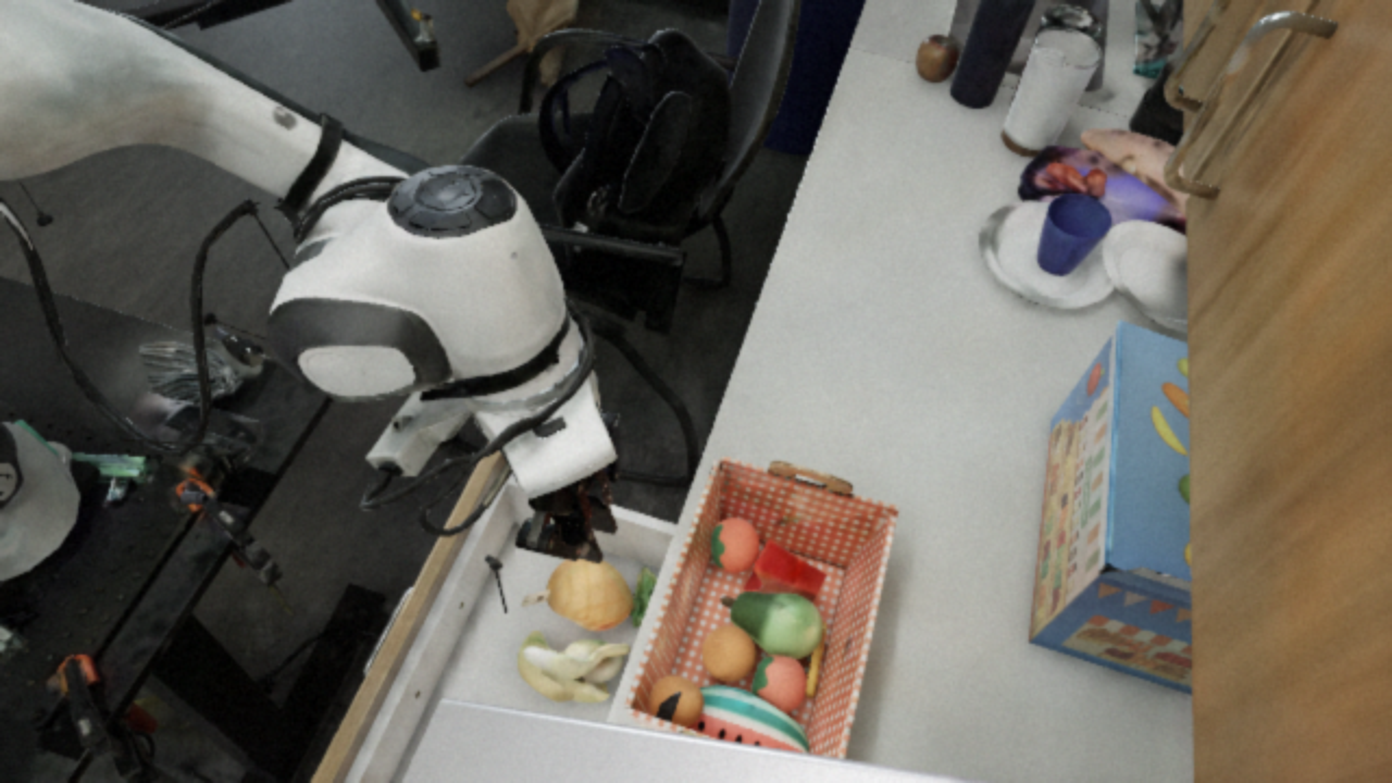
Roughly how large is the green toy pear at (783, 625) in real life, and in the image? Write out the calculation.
Physical size ≈ 8.3 cm
Edge pixels: (733, 622), (823, 628)
Size in pixels = √((823 − 733)² + (628 − 622)²) = 90 px
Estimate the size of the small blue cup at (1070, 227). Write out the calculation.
Physical size ≈ 10.2 cm
Edge pixels: (1039, 265), (1094, 200)
Size in pixels = √((1094 − 1039)² + (265 − 200)²) = 85 px
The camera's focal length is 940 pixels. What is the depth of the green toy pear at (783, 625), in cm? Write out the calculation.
Distance = focal length × physical size ÷ size in pixels = 940 × 8.3 ÷ 90 = 86.7 cm
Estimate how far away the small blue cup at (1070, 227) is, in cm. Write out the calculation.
Distance = focal length × physical size ÷ size in pixels = 940 × 10.2 ÷ 85 = 112.8 cm
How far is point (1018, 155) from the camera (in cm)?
135.6
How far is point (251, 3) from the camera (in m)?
0.984
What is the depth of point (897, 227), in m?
1.250
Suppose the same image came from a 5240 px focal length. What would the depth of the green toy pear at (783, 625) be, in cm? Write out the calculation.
Distance = focal length × physical size ÷ size in pixels = 5240 × 8.3 ÷ 90 = 483.2 cm
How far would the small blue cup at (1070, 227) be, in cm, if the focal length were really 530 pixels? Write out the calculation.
Distance = focal length × physical size ÷ size in pixels = 530 × 10.2 ÷ 85 = 63.6 cm
